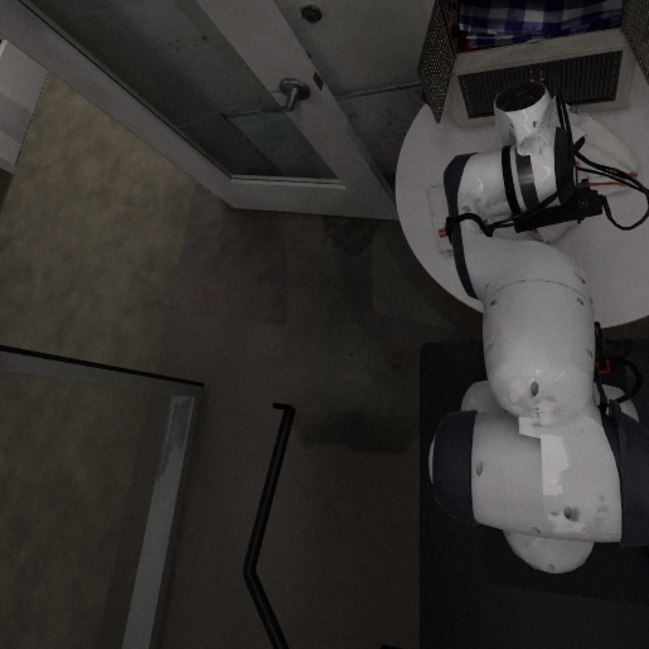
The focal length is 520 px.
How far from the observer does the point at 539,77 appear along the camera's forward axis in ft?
3.899

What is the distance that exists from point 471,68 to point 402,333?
3.926 ft

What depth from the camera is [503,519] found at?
1.640 ft

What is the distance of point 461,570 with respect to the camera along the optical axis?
1.205 meters

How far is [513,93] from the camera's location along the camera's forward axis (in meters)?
0.657

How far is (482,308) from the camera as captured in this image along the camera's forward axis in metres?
1.344

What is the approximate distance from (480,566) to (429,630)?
16.8 centimetres

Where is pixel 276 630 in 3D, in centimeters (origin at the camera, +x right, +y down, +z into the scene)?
(-6.5, 46.9, 95.9)

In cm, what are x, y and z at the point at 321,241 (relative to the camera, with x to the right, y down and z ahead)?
(0.6, -42.5, 242.8)

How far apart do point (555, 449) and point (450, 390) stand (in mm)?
810

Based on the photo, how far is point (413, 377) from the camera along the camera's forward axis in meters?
2.136

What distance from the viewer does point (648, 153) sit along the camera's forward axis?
1.234m

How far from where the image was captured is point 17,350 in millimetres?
1672

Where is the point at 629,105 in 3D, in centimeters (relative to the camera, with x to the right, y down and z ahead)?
(84.4, -60.8, 127.2)

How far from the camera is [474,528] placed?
120.7 cm
